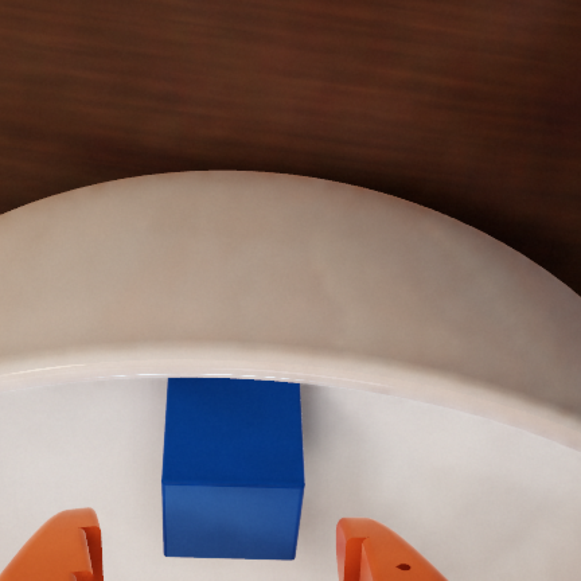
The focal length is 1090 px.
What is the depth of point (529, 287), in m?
0.112
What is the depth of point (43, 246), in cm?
10.9
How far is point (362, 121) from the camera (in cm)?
13.8
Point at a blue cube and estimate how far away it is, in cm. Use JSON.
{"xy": [242, 436], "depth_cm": 15.0}
